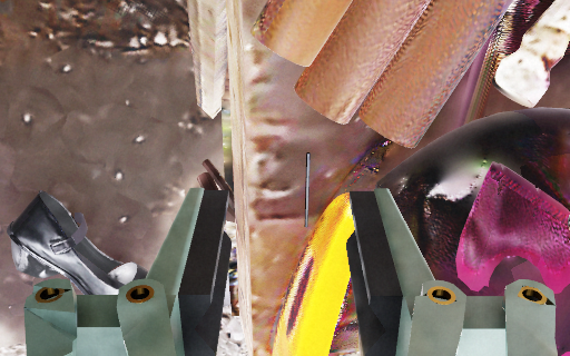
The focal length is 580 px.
Of point (554, 179) and point (366, 83), which do my fingertips lie closer to? Answer: point (366, 83)
How much approach distance remains between the fingertips and the off-white knobbly rod near (527, 77) in mm? Leave out the unit. Answer: 58
Required end-effector translation to point (493, 11) in mm? Leave out the unit. Use signs: + is right and down and forward. Answer: (+70, -54, +46)
How far across, left or right, is the off-white knobbly rod near (527, 77) from the jaws in mm? Leave out the unit. Count right as positive. Answer: +91
